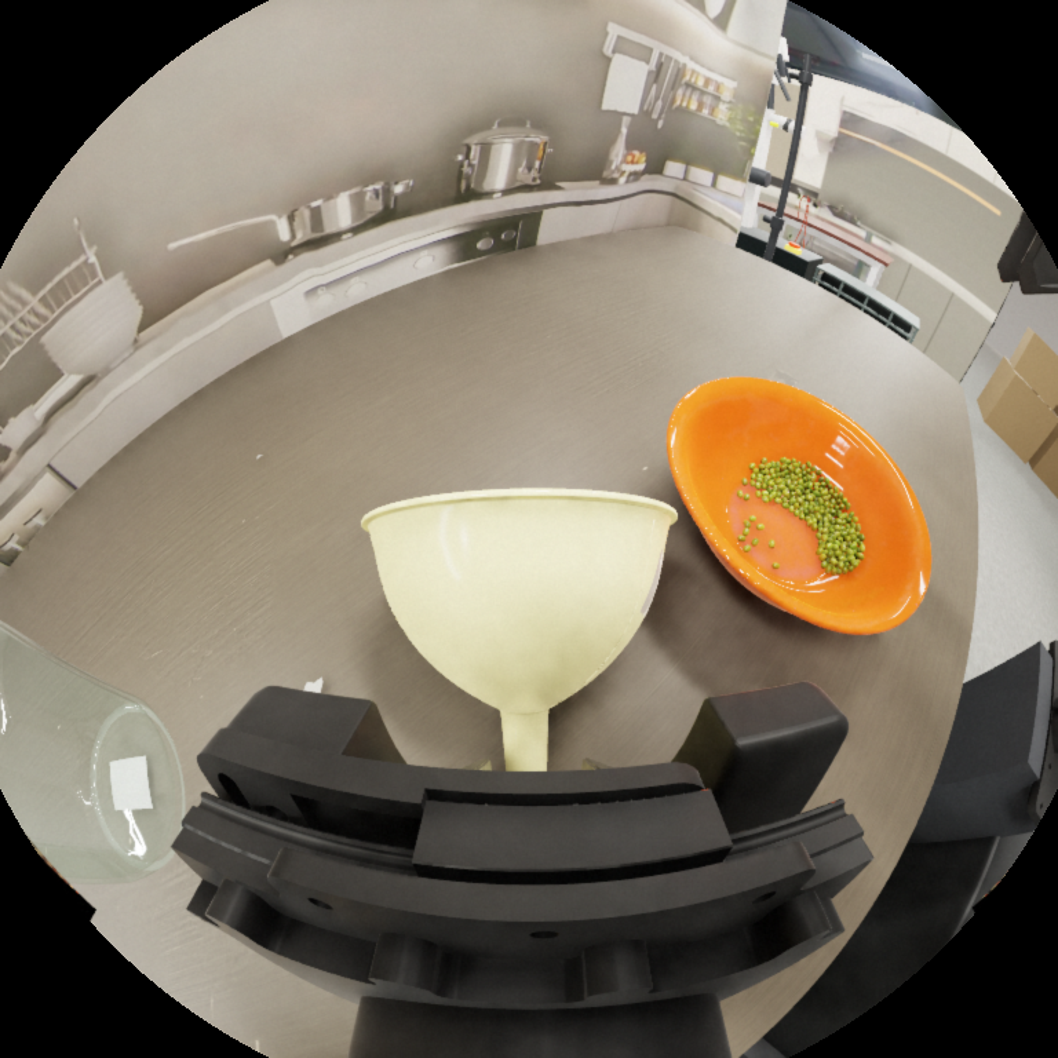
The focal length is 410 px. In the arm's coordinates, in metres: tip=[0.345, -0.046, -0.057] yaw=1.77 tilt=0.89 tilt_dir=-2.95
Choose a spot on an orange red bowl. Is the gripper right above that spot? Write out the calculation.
Orange red bowl: pixel (701, 422)
Going straight down, the gripper lands at: (536, 768)
Offset right in the picture ≈ 0.096 m
Offset up in the picture ≈ 0.169 m
Picture right, in the arm's axes = (cos(yaw), sin(yaw)) = (cos(1.77), sin(1.77)) = (-0.198, 0.980)
Picture up, in the arm's axes = (-sin(yaw), cos(yaw)) = (-0.980, -0.198)
Move = offset right × picture right + offset up × picture up = 0.096 × (-0.198, 0.980) + 0.169 × (-0.980, -0.198) = (-0.185, 0.061) m
Goal = tip + move = (0.345, -0.046) + (-0.185, 0.061) = (0.160, 0.015) m
Distance to move = √((-0.185)² + 0.061²) = 0.195 m
Lined up (within 0.02 m)? 0.195 ≥ 0.02, so no
